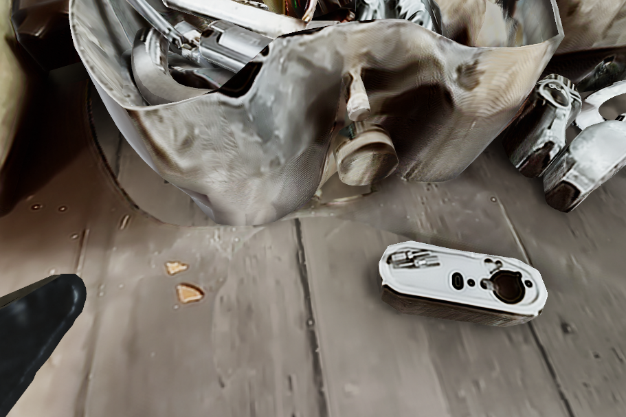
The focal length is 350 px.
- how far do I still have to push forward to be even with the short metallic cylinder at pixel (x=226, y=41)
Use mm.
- 266 millimeters forward.
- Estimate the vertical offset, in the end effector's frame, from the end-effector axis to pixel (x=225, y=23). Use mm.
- 52 millimeters up.
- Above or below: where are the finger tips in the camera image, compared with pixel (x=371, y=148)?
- Below.
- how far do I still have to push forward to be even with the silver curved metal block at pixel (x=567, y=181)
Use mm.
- 237 millimeters forward.
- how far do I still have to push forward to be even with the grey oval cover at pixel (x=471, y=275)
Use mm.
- 165 millimeters forward.
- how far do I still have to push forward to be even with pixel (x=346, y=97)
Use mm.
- 196 millimeters forward.
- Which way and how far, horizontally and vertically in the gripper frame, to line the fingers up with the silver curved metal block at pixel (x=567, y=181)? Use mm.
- 196 millimeters right, 75 millimeters down.
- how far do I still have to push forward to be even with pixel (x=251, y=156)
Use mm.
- 166 millimeters forward.
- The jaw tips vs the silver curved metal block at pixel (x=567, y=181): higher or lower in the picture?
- Lower.
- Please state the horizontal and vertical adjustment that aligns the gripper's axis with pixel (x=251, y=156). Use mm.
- 67 millimeters left, 30 millimeters down.
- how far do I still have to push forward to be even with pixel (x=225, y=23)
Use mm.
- 291 millimeters forward.
